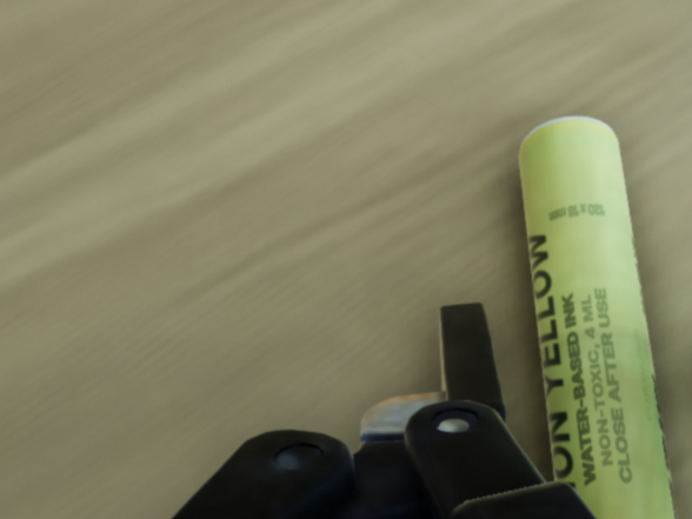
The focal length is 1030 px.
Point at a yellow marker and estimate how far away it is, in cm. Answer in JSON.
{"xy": [563, 180], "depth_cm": 17.5}
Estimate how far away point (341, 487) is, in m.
0.12
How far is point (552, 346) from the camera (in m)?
0.17
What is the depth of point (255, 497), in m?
0.11
